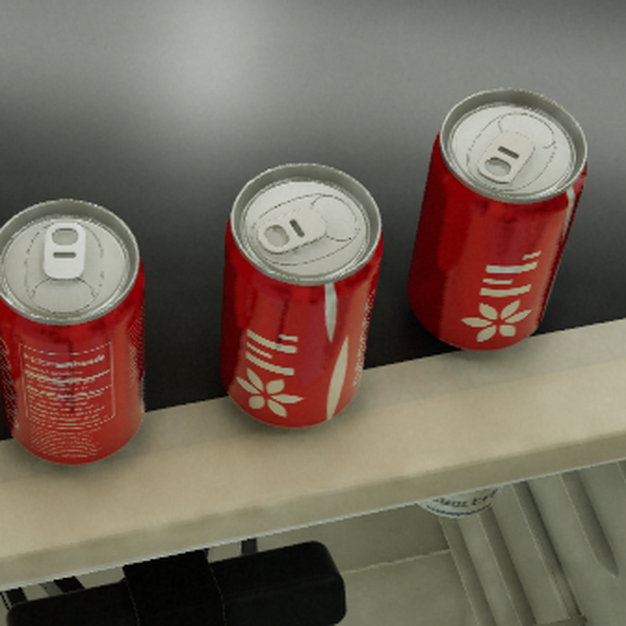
Q: Tell me how wide the red soda can seen at (474, 298) is.
A: Approx. 5.5 cm.
Q: I'd like the distance from the camera to the red soda can seen at (474, 298).
A: Approx. 67.7 cm.
Q: What does the red soda can seen at (474, 298) measure lengthwise?
A: Approx. 10.7 cm.
